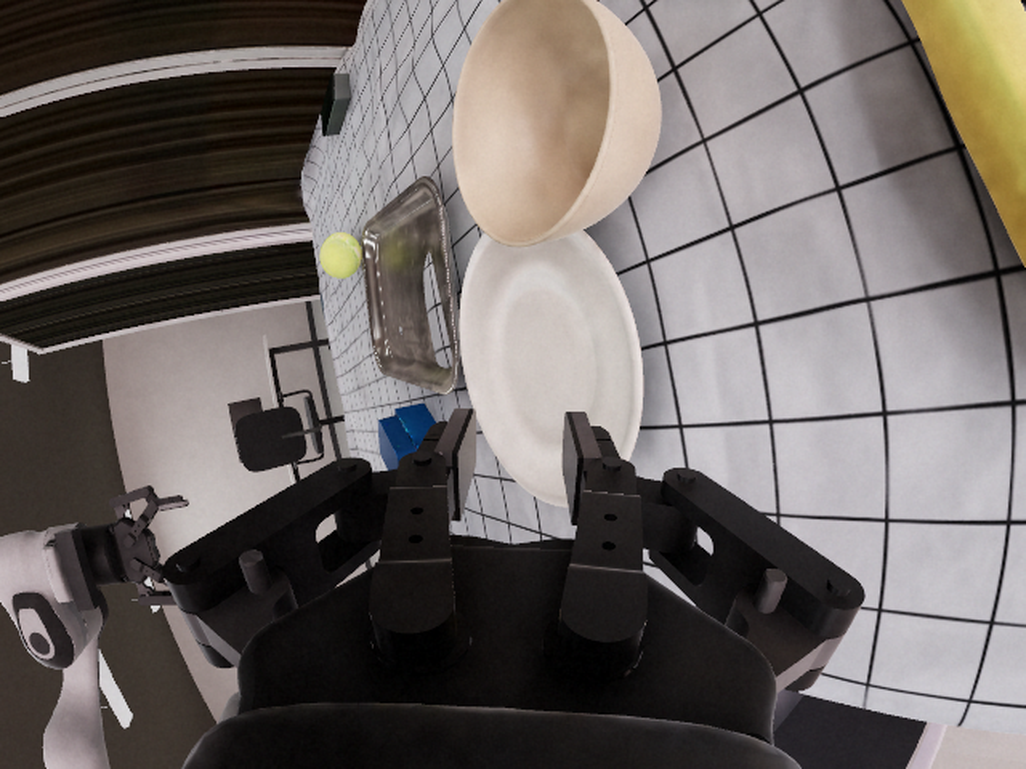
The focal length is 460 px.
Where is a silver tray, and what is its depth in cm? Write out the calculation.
Location: (398, 257)
Edge pixels: (400, 193), (420, 387)
Apparent size = sqrt((420 - 400)^2 + (387 - 193)^2) = 195 px
Physical size: about 18.7 cm
Depth = focal length * physical size / apparent size = 460 * 18.7 / 195 = 44.1 cm
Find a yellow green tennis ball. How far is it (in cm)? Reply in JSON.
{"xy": [335, 255], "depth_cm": 57.6}
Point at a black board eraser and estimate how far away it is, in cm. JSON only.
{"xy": [334, 104], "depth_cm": 55.2}
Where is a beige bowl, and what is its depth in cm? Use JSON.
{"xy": [544, 152], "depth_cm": 22.4}
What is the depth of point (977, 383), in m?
0.089
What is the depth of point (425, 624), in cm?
5.4
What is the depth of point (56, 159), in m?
0.457
